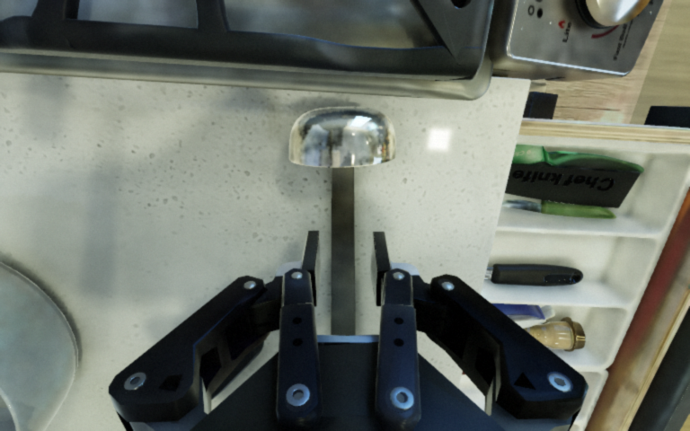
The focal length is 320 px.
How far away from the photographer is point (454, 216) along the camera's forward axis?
22.1 cm

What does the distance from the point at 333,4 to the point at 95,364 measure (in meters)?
0.314

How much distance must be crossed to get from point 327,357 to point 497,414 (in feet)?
0.168

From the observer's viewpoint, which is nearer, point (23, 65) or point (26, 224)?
point (23, 65)

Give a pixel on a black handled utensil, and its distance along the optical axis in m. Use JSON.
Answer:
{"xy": [512, 272], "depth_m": 0.391}

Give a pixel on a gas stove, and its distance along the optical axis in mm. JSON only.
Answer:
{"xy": [44, 25], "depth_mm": 138}

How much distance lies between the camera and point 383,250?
0.513 feet

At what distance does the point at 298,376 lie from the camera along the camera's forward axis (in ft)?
0.287

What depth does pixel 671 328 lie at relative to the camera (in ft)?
1.143

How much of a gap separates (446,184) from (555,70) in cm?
8.7

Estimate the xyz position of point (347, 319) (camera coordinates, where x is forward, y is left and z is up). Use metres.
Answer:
(0.243, -0.002, -0.078)

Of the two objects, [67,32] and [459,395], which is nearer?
[459,395]

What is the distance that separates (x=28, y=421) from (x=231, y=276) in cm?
14.0

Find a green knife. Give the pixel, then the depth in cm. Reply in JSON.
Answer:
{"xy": [518, 156], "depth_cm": 35.6}

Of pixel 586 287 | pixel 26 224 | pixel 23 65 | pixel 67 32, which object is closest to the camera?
pixel 67 32

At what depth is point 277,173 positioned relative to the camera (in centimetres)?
20.9

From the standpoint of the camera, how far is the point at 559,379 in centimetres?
9.1

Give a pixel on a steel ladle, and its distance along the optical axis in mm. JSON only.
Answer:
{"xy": [340, 129], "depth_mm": 144}

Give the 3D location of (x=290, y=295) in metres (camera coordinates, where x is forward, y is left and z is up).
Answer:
(0.123, 0.021, -0.031)

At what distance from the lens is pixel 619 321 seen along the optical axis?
39.6 cm

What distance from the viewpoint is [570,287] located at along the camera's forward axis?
40.4 cm
